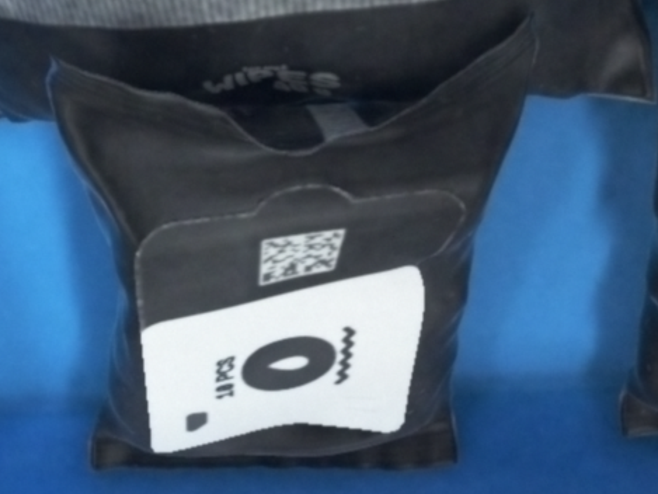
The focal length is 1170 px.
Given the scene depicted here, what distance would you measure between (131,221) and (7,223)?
7.6 cm

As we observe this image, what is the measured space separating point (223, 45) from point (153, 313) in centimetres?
4.7

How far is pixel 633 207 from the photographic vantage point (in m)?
0.255

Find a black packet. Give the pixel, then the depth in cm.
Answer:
(340, 354), 23.3 cm

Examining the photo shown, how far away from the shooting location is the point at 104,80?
0.169m

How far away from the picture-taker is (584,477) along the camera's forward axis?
27.7 centimetres

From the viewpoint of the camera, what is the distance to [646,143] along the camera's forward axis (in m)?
0.244

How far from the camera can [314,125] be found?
0.187 metres

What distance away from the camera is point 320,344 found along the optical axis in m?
0.228

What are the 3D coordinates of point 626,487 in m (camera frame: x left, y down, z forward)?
(-0.068, 0.055, 0.276)

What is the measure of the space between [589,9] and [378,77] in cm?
3.8

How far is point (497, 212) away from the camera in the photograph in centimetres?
25.4

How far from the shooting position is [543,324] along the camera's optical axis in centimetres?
27.9

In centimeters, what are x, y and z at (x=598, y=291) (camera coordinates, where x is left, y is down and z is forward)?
(-6.1, 1.0, 27.3)
